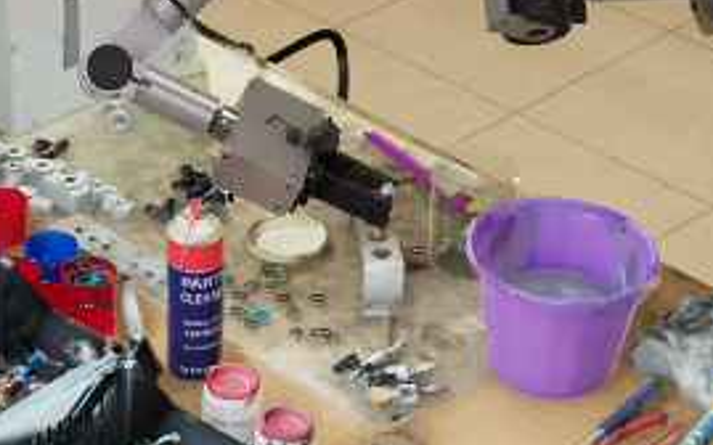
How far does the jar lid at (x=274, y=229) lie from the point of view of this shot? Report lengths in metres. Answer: The camera is 2.92 metres from the jar lid at (x=274, y=229).
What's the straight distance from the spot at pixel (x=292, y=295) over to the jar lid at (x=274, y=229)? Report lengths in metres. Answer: They're about 0.12 metres apart.
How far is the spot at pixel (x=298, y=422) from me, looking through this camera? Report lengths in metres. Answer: Estimated at 2.55 metres.
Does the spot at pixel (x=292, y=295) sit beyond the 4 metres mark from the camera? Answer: No
